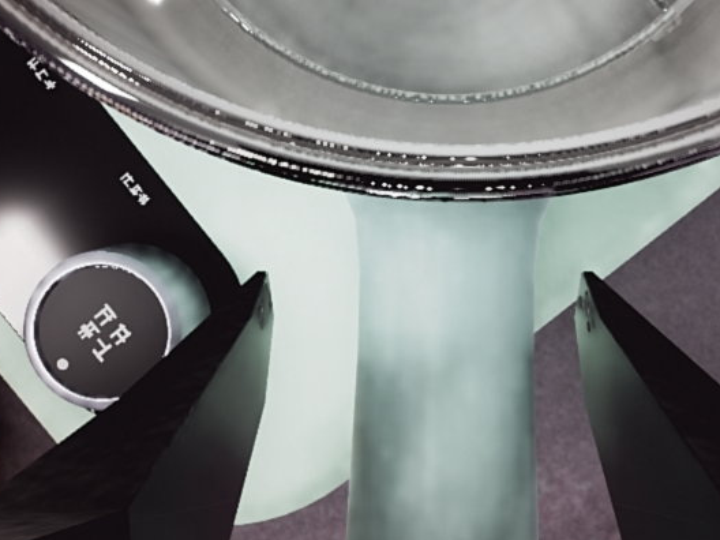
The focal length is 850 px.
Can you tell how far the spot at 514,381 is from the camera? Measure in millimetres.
Around 124 mm
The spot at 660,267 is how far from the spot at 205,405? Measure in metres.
Around 0.164 m
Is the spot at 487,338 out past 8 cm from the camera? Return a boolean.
True
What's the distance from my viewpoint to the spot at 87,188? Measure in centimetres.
Around 19.0 cm
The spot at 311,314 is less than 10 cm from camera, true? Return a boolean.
False
